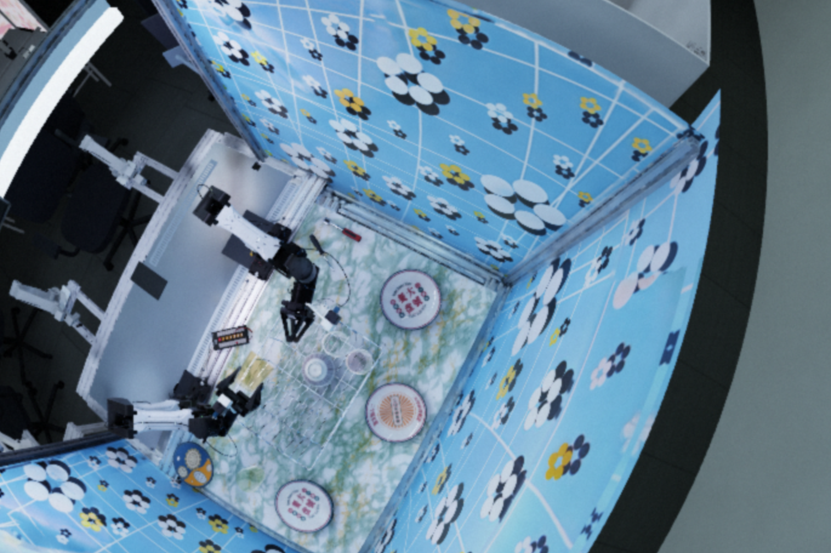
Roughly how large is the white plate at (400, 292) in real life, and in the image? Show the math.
Real size: about 19.6 cm
Edge pixels: (410, 269), (410, 330)
Size in the image = 330 - 269 = 61 px
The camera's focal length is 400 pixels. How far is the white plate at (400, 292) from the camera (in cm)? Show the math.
Depth = focal length * real size / size in the image = 400 * 19.6 / 61 = 128.5 cm
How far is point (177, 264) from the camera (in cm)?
129.1
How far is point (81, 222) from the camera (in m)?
1.606
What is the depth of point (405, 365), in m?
1.251
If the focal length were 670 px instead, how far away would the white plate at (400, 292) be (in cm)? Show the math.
Depth = focal length * real size / size in the image = 670 * 19.6 / 61 = 215.3 cm
